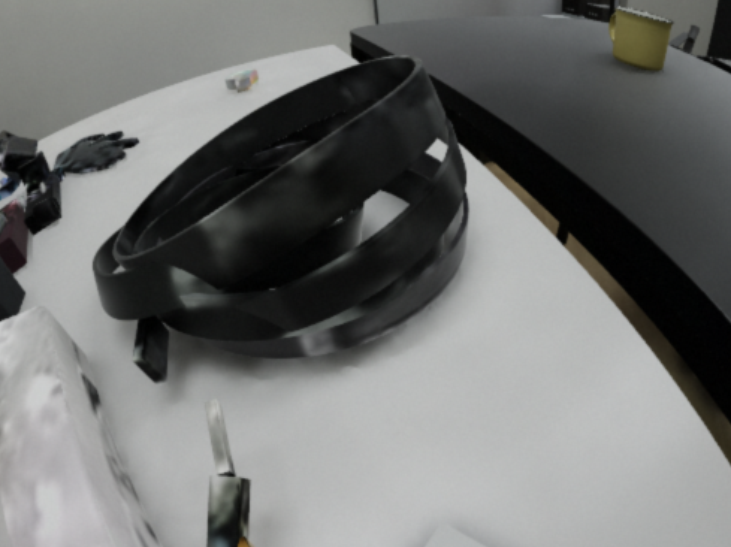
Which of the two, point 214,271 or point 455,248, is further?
point 455,248

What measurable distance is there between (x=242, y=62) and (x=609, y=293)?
1425 millimetres

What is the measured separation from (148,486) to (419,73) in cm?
23.2

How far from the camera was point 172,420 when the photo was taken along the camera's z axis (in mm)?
186

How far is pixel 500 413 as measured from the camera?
0.564 ft

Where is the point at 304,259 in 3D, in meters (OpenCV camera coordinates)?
(-0.028, -0.007, 0.192)

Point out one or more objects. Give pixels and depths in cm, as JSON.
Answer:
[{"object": "yellow mug", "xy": [634, 50], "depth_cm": 47.3}, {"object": "black coiled band", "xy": [314, 190], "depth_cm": 16.1}]

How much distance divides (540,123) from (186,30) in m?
1.29

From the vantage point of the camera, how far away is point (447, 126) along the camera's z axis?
0.679 feet

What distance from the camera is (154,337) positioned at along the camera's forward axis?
0.622 feet

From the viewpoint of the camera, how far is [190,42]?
1.18m

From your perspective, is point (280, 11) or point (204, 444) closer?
point (204, 444)

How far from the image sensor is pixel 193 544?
0.14m

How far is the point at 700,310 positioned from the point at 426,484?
6.94 inches

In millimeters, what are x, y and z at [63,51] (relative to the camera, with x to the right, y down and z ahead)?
(-959, -726, 972)

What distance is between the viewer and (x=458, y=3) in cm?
149.7

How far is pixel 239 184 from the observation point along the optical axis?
0.32 meters

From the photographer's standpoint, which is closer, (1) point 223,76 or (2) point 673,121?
(2) point 673,121
